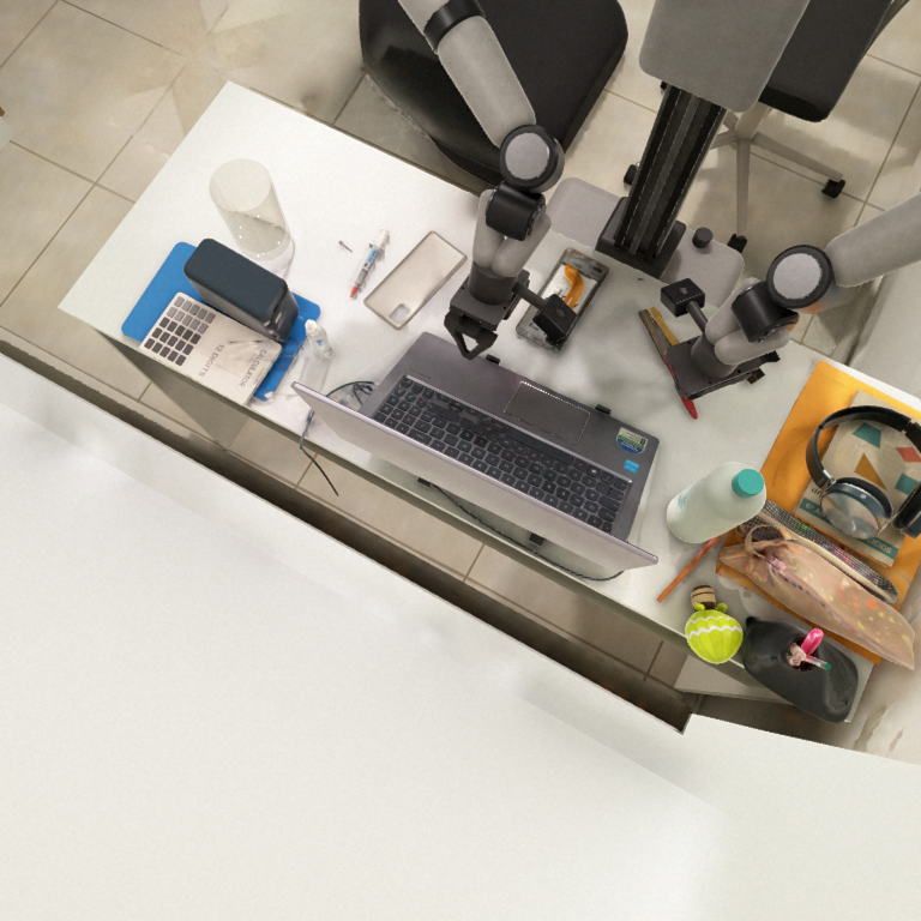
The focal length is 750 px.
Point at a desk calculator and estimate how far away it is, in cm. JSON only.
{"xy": [242, 354], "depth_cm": 103.2}
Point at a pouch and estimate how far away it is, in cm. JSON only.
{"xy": [837, 609], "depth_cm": 87.2}
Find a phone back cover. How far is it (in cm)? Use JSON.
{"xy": [417, 272], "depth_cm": 108.0}
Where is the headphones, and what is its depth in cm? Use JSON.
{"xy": [861, 505], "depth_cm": 90.1}
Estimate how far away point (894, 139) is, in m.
1.99
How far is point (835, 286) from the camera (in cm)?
75.2
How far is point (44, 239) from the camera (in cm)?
191.7
